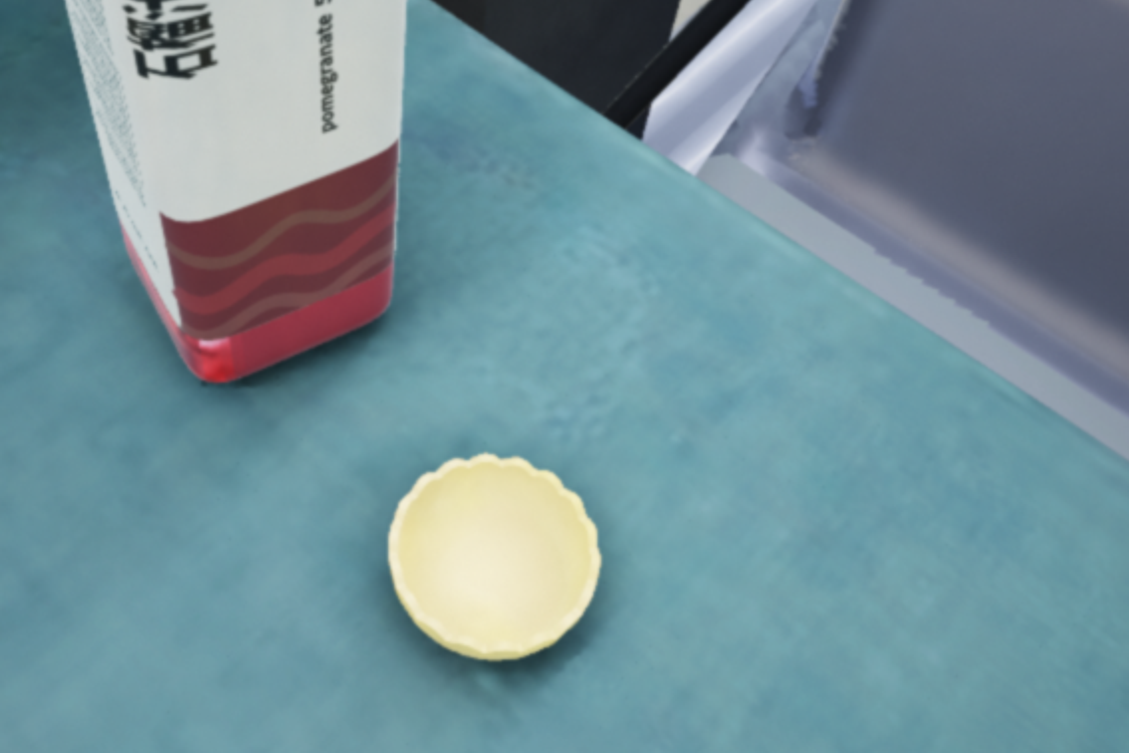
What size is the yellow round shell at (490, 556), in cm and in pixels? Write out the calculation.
Actual span ≈ 4.7 cm
Edges: (388, 556), (599, 556)
Apparent span = 599 - 388 = 211 px
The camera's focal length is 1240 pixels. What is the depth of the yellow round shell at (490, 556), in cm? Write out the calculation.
Depth = focal length · actual span / apparent span = 1240 · 4.7 / 211 = 27.6 cm
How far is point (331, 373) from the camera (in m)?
0.324
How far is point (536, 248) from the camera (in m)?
0.350
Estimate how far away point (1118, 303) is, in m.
0.494
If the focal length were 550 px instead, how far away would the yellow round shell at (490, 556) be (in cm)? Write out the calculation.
Depth = focal length · actual span / apparent span = 550 · 4.7 / 211 = 12.3 cm
